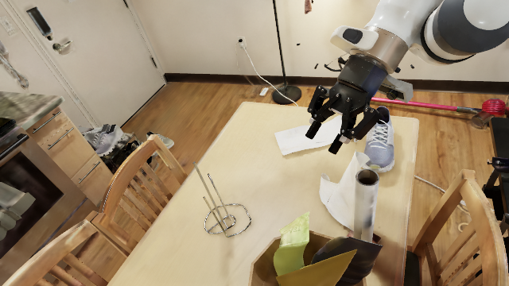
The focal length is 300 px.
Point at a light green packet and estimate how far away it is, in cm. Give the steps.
Pixel: (292, 256)
Edge pixels: (280, 240), (306, 245)
Size in the image = √((306 - 280)² + (245 - 240)²) = 26 px
True size ≈ 5.6 cm
Depth = focal length · true size / size in the image = 300 · 5.6 / 26 = 64.6 cm
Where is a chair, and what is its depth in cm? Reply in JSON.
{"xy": [461, 184], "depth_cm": 78.1}
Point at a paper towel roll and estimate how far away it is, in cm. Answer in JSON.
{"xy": [362, 197], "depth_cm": 62.4}
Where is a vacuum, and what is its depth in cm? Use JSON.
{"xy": [482, 115], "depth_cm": 195.1}
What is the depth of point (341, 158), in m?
1.031
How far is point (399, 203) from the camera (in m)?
0.859
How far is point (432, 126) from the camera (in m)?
2.094
